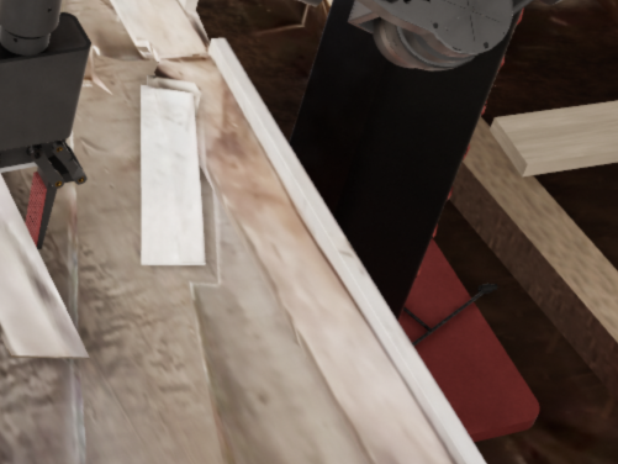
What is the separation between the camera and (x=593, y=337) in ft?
8.619

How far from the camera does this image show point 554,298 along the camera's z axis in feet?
8.798

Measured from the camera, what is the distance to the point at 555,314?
2.689 m

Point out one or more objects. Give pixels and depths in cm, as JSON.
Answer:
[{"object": "wooden slat rack", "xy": [550, 248], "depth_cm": 269.1}, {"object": "white wood strip", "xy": [175, 220], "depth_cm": 164.3}]

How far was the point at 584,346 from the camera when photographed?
2652 mm

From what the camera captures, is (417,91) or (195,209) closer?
(195,209)

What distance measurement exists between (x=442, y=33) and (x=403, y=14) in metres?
0.032

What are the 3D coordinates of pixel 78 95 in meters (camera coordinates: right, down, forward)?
(-0.175, -0.103, 1.443)

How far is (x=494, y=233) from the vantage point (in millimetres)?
2768

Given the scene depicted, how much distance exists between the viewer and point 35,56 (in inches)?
54.74

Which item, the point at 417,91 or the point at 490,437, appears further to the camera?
the point at 490,437

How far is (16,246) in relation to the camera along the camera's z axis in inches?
61.08

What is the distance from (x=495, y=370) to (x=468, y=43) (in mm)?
1239

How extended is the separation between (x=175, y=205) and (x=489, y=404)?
97.8 centimetres

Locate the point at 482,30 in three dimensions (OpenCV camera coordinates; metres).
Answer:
(0.125, -0.146, 1.391)

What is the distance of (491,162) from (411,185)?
1.687ft

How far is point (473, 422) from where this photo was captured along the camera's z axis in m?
2.503
